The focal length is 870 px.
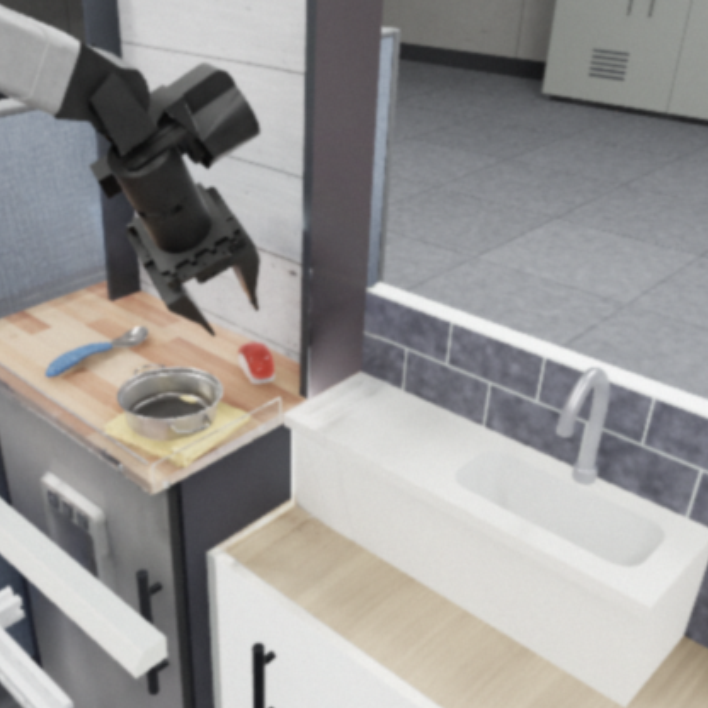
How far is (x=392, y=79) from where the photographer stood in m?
1.508

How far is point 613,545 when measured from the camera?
78.1 centimetres

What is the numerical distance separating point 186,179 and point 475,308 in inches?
72.64

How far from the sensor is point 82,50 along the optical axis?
615 mm

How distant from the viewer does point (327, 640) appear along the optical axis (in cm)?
76.0

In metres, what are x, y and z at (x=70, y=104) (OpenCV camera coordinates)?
(-0.209, -0.184, 0.627)

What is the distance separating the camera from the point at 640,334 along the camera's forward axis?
2.402 meters

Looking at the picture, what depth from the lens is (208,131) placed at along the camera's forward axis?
2.281 ft

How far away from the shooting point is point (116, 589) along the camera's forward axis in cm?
93.0

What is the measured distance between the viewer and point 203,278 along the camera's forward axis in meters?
0.770

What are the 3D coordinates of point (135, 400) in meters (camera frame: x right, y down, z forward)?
(-0.216, 0.046, 0.838)

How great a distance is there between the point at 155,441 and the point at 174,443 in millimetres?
22

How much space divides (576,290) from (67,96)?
2183 mm
